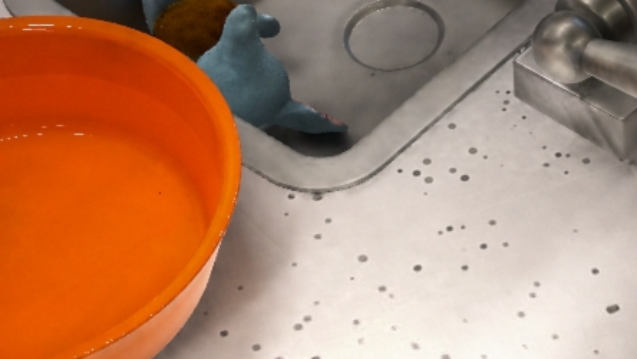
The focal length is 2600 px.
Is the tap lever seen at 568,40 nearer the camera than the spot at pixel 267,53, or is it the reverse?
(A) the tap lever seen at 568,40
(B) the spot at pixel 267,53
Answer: (A)
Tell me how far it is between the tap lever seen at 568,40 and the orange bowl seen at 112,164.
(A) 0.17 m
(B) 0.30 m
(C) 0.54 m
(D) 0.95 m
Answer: (A)
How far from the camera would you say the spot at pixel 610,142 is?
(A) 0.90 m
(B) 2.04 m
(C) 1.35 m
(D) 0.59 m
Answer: (A)
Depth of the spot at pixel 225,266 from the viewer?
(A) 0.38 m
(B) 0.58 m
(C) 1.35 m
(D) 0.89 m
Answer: (D)
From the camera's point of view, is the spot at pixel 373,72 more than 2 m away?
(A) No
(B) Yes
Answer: (A)
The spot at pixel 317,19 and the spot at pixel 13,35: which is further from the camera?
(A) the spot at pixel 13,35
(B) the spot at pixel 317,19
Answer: (B)
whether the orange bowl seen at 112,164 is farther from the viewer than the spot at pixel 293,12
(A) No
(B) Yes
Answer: (A)
